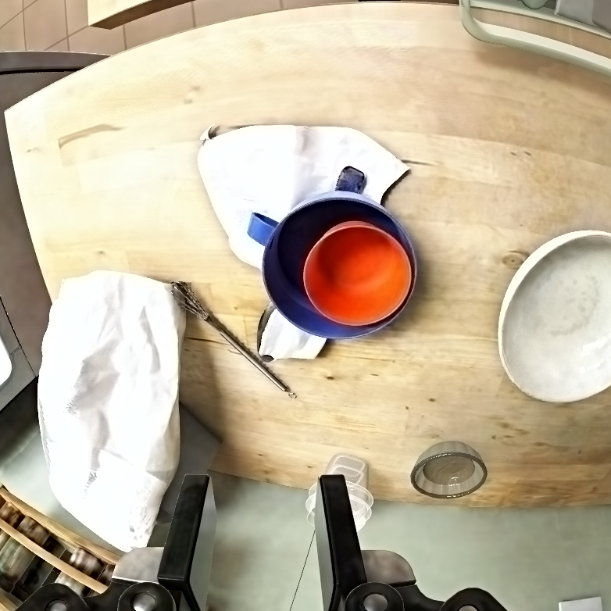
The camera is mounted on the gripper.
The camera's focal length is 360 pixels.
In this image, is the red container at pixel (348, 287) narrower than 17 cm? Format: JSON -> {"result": true}
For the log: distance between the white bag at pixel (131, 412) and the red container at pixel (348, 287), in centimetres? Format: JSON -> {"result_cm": 23.7}
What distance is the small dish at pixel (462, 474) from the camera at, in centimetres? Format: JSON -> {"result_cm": 36.7}
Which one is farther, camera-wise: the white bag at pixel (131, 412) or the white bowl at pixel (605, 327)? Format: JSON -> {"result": "white bag"}
